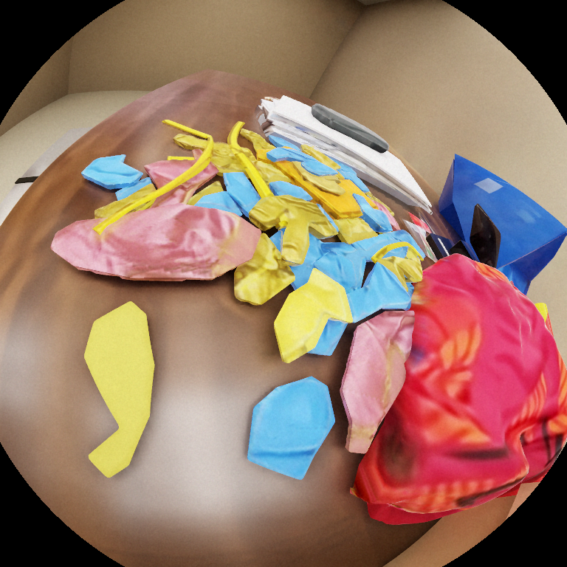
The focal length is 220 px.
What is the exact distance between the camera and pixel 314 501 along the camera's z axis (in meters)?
0.073

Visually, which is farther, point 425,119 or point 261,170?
point 425,119

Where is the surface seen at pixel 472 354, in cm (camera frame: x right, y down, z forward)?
(11.5, 4.3, 9.7)

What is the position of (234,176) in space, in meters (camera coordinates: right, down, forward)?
(-0.040, -0.088, 0.165)

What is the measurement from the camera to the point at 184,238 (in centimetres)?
10.6

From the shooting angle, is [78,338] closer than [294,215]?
Yes

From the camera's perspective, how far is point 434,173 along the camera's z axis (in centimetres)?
101.8

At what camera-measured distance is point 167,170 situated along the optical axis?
0.142 meters

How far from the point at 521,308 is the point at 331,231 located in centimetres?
18.8

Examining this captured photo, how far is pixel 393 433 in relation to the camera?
0.091 meters

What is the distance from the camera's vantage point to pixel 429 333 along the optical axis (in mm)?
122

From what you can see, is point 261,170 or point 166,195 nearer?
point 166,195

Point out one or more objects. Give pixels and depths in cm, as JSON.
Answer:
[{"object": "large pink balloon", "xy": [215, 232], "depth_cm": 11.6}, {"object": "loose blue balloon", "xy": [289, 417], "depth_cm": 8.9}, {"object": "loose yellow balloon", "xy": [117, 368], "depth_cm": 7.1}, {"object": "black phone holder", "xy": [480, 239], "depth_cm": 25.6}, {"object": "mustard-yellow balloon", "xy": [251, 275], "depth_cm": 12.1}]

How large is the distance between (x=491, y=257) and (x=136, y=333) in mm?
443

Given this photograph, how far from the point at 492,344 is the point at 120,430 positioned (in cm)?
20.0

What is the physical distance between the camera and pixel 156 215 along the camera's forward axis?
10.6 cm

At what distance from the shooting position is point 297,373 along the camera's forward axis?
0.111 metres

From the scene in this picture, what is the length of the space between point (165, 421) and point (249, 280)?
82 millimetres
